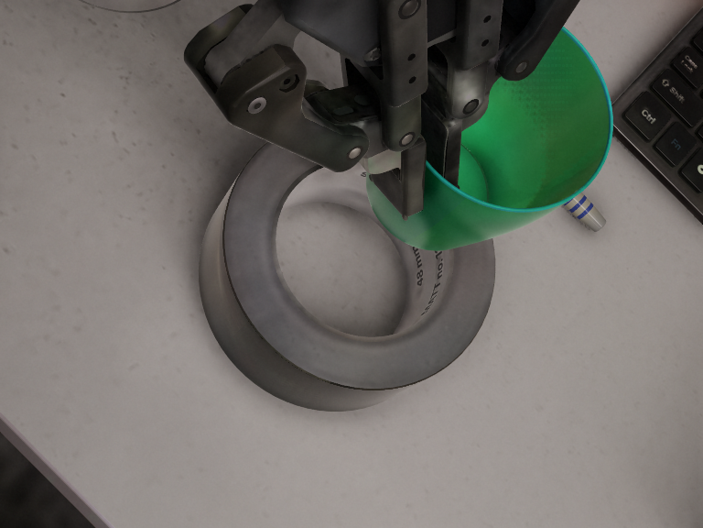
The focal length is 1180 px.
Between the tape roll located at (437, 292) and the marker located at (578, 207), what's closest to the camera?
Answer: Should be the tape roll.
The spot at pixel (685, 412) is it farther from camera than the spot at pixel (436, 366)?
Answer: yep
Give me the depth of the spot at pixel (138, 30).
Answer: Somewhere near 21.1 in.
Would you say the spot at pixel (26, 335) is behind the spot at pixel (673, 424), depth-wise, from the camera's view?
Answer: nope
